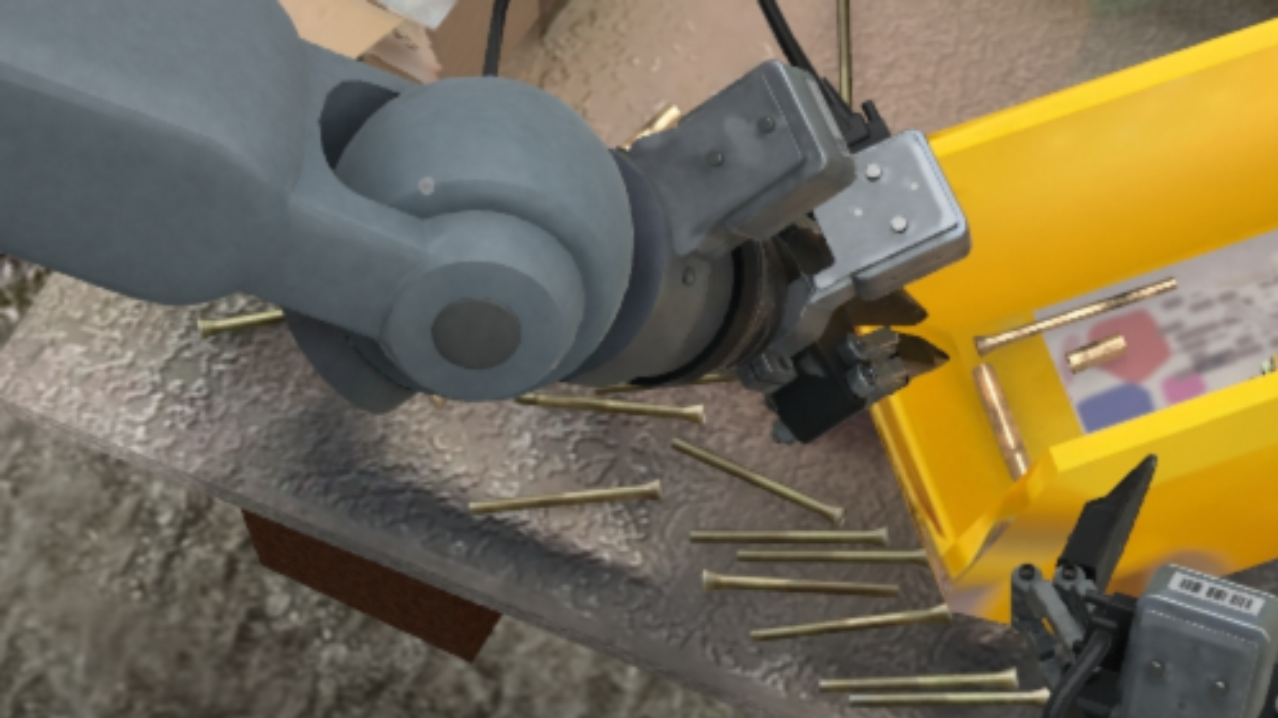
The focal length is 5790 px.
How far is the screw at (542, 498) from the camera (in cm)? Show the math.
Real size ≈ 6.9 cm
Edges: (470, 504), (661, 490)
Size in pixels = √((661 − 470)² + (504 − 490)²) = 192 px
Depth = focal length × real size / size in pixels = 5790 × 6.9 / 192 = 208.1 cm
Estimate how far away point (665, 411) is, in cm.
208.9
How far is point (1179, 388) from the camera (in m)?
2.075
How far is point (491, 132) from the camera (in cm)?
171.8
